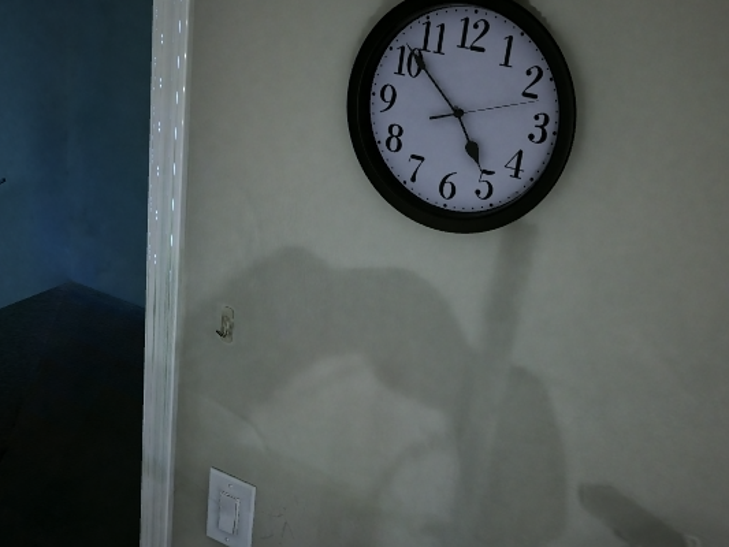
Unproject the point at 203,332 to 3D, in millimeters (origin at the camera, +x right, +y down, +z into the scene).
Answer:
(-222, 82, 1194)

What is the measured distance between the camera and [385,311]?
3.435ft

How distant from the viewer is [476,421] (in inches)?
40.60

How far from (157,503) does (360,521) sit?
34.9cm

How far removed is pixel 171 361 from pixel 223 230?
0.728 ft

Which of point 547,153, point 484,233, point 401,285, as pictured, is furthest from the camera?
point 401,285

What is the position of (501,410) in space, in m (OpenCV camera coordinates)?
(0.158, 0.159, 1.011)

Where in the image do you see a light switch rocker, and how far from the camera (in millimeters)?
(226, 502), 1258 millimeters

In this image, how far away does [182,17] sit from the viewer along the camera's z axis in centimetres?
104.5

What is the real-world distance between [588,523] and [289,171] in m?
0.538

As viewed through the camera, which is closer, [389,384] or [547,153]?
[547,153]

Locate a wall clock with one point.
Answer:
(476, 116)

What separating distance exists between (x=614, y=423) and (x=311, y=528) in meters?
0.471

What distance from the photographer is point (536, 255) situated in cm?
93.5

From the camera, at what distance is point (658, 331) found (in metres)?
0.897

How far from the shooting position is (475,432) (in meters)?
1.036

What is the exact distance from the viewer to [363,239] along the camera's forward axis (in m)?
1.032

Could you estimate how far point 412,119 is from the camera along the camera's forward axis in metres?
0.936

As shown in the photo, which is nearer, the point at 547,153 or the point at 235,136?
the point at 547,153
